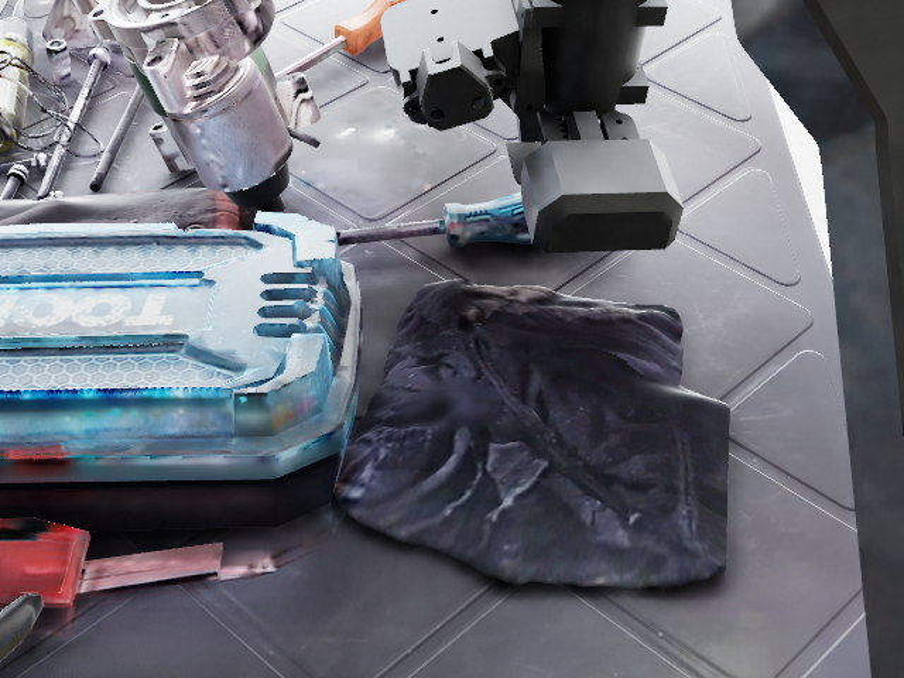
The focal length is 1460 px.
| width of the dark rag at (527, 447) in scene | 6.1 inches |
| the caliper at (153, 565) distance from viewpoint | 22.1 inches |
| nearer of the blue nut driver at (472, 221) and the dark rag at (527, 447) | the dark rag |
